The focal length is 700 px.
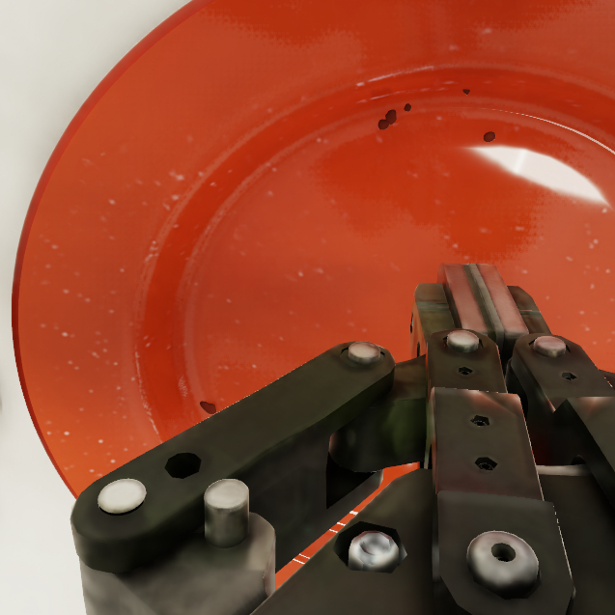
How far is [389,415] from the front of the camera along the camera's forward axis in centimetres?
11.5

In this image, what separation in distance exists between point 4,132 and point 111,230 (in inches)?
2.08

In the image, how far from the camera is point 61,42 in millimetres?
198

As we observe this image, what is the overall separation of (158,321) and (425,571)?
0.156 metres

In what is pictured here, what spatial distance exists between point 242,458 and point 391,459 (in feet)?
0.115

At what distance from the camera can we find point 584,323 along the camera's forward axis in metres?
0.217

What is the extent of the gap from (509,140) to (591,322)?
0.066m

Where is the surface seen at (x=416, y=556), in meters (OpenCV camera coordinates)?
(0.012, 0.028, 0.080)

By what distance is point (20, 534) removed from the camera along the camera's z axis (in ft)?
0.987

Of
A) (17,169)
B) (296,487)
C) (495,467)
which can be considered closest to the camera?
(495,467)

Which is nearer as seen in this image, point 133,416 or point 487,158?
point 487,158

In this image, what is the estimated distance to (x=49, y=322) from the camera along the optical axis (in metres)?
0.206

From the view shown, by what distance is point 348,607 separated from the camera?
74 mm

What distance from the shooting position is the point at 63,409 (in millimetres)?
222

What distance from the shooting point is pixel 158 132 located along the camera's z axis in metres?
0.176

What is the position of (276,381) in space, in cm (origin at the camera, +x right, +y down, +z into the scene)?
(-0.5, 1.2, 11.0)

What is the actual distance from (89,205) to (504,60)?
0.112 metres

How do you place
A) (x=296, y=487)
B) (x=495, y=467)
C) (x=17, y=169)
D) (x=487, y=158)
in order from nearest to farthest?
(x=495, y=467) < (x=296, y=487) < (x=487, y=158) < (x=17, y=169)

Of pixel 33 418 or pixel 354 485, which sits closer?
pixel 354 485

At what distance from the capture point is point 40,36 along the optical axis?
0.647 ft

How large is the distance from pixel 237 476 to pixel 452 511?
3.0 centimetres

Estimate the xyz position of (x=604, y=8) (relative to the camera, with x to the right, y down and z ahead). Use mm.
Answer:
(67, -67, 154)
